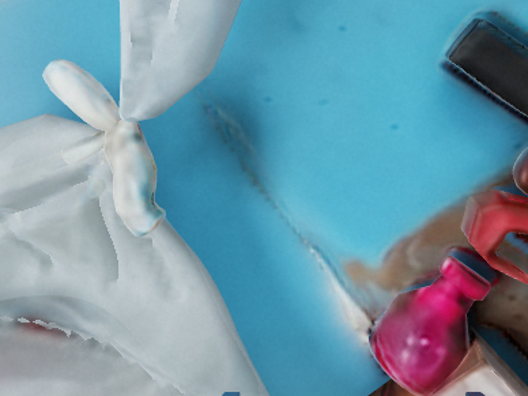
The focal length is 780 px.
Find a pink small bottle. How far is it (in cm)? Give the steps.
Location: (415, 324)
Edge pixels: (391, 378), (473, 269)
Size in the image = sqrt((473 - 391)**2 + (378 - 269)**2) = 136 px
Actual size ~ 4.6 cm
Depth = focal length * actual size / size in the image = 780 * 4.6 / 136 = 26.4 cm
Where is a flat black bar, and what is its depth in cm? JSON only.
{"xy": [471, 53], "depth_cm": 22.8}
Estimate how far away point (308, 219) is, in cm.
26.6
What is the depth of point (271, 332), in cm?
28.5
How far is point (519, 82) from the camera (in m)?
0.23
